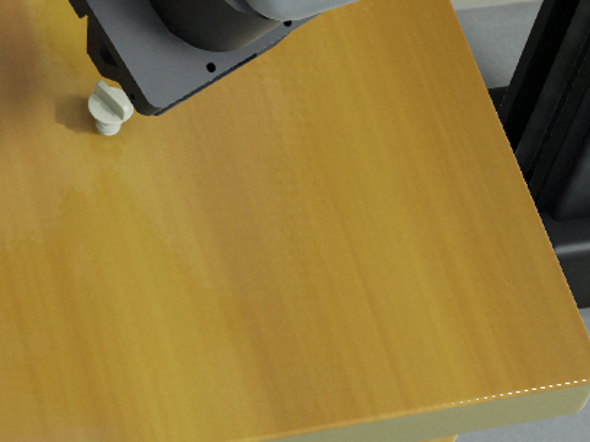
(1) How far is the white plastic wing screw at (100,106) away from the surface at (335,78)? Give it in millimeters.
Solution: about 118 millimetres
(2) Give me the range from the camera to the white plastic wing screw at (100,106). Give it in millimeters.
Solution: about 977 millimetres
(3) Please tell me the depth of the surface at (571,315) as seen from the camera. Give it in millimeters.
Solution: about 978 millimetres
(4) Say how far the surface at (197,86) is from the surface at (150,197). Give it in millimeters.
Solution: about 129 millimetres
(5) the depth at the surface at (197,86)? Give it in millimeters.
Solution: about 855 millimetres
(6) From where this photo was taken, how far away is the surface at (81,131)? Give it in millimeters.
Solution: about 989 millimetres
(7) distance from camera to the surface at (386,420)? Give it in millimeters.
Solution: about 934 millimetres
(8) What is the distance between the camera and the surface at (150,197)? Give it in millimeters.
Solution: about 975 millimetres
